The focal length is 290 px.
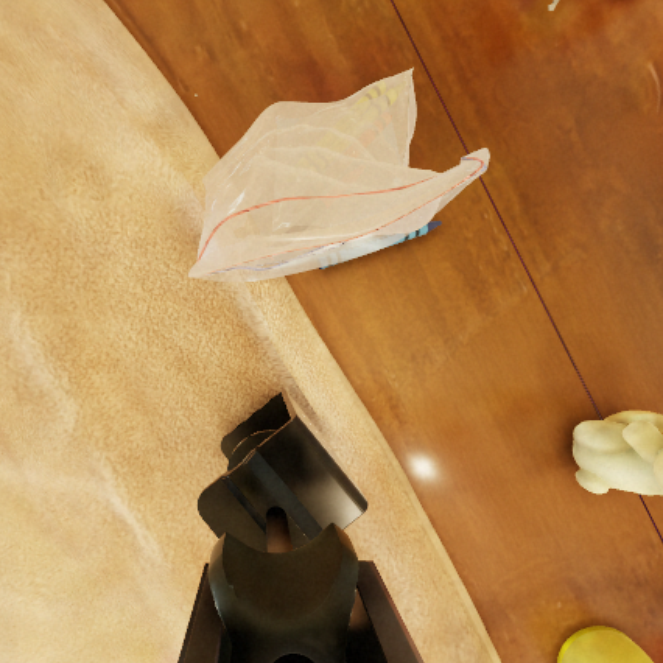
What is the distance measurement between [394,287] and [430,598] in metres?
0.215

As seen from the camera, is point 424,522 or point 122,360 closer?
point 122,360

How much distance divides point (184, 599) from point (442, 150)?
355mm

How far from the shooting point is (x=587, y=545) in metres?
0.247

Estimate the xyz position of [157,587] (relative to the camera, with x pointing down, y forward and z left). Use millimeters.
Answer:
(179, 159, 123)

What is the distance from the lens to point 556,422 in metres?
0.243

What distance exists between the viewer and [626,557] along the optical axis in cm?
25.4

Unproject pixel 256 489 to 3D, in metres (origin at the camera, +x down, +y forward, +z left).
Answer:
(0.060, 0.098, 0.031)

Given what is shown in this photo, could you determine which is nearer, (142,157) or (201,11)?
(142,157)

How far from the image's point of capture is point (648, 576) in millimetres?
258

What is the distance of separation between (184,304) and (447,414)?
0.197 metres

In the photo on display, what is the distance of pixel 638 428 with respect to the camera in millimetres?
200

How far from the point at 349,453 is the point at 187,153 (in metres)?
0.220

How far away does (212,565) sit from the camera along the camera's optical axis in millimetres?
56

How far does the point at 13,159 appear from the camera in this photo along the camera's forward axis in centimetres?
15.0

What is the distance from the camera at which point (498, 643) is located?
0.230 m

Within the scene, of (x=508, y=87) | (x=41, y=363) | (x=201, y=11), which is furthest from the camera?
(x=508, y=87)
